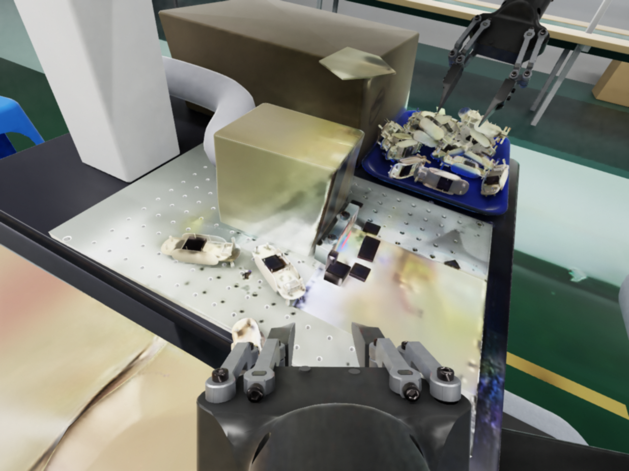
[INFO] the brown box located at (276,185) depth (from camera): 0.364 metres
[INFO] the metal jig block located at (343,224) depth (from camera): 0.424 metres
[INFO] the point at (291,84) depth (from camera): 0.540 metres
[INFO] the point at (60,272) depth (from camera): 0.451 metres
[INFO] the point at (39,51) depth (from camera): 0.397 metres
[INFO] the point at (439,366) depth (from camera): 0.122 metres
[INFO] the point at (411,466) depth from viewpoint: 0.070 metres
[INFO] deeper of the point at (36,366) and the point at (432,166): the point at (432,166)
